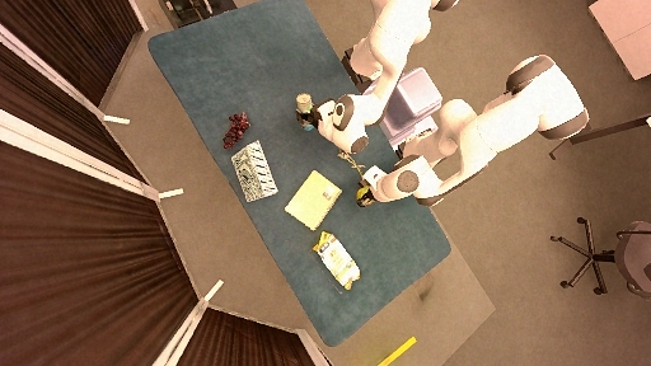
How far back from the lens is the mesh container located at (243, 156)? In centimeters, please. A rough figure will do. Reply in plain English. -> Roughly 111 centimetres.
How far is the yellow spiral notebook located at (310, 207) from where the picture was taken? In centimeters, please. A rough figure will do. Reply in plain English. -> Depth: 120 centimetres.
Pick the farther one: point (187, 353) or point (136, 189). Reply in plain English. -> It would be point (136, 189).
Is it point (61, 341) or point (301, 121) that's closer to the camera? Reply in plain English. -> It's point (61, 341).
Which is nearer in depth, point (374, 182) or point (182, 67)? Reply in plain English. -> Point (374, 182) is nearer the lens.
